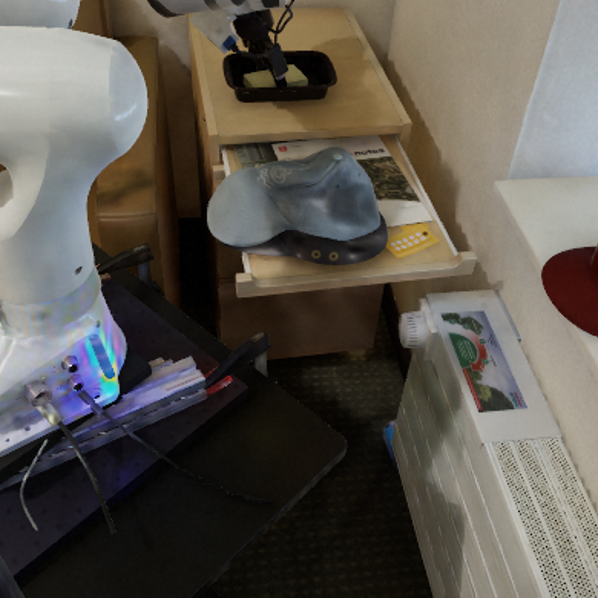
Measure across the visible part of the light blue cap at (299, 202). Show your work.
Actual size ≈ 27.1 cm
Edge pixels: (208, 225), (372, 185)
Size in the image = √((372 − 208)² + (225 − 185)²) = 169 px
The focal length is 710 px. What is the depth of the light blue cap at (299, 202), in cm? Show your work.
Depth = focal length × actual size / size in the image = 710 × 27.1 / 169 = 113.9 cm
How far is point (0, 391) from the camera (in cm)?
70.1
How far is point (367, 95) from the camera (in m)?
1.443
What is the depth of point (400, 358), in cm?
188.9
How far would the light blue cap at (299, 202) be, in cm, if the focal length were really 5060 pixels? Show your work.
Depth = focal length × actual size / size in the image = 5060 × 27.1 / 169 = 811.4 cm
